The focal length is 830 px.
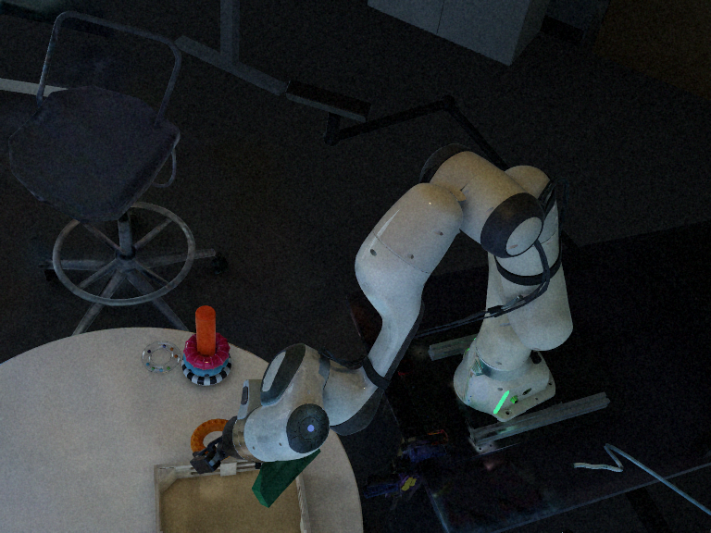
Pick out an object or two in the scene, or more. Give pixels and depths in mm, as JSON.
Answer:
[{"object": "orange ring toss post", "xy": [207, 322], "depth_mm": 1658}, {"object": "clear ring", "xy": [172, 365], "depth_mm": 1782}, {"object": "pink ring", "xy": [219, 354], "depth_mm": 1740}, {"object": "high chair", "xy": [94, 172], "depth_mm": 2604}]

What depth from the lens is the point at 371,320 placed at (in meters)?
1.918

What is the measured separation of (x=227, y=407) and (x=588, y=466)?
838 mm

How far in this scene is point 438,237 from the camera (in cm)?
119.1

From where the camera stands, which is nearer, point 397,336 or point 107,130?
point 397,336

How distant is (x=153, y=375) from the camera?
1.782 meters

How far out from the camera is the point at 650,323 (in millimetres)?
2028

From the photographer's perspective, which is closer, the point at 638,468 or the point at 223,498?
the point at 223,498

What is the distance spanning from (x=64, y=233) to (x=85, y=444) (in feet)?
5.138

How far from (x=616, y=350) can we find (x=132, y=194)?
1499 millimetres

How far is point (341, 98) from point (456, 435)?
73.5cm

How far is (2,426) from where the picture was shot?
5.458 feet

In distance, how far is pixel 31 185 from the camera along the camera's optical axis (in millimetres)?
2540

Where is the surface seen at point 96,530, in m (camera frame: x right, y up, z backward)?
(-0.483, -0.493, -1.548)

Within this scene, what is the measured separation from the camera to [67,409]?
1705 mm

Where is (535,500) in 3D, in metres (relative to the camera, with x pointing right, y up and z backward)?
(0.365, -0.474, -1.681)

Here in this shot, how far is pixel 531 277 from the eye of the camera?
1.412 metres
